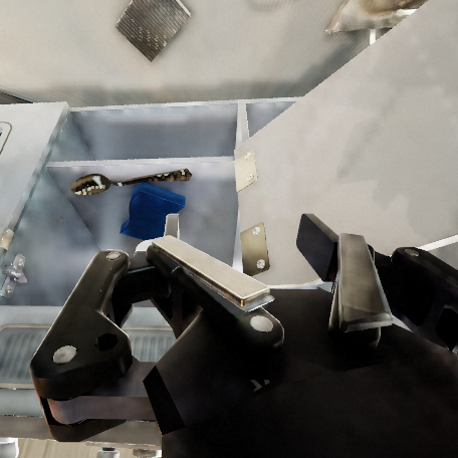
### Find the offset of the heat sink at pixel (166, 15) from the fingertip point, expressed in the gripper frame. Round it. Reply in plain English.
5 cm left, 16 cm up and 29 cm forward to reach the heat sink at pixel (166, 15).

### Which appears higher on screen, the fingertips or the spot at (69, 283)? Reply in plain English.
In the photo, the fingertips appear higher than the spot at (69, 283).

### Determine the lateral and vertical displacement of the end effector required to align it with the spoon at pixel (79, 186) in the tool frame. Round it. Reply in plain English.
To center the spoon at pixel (79, 186) on the tool axis, the gripper moves 16 cm left and 4 cm down.

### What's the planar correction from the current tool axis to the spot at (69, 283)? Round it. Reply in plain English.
To center the spot at (69, 283) on the tool axis, the gripper moves 19 cm left and 17 cm down.

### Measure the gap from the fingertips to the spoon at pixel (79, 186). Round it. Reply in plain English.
26 cm, roughly.

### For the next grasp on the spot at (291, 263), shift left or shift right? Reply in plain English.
Easy: right.

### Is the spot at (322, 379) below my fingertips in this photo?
Yes.

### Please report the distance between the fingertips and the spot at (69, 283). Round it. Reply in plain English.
Close to 31 cm.

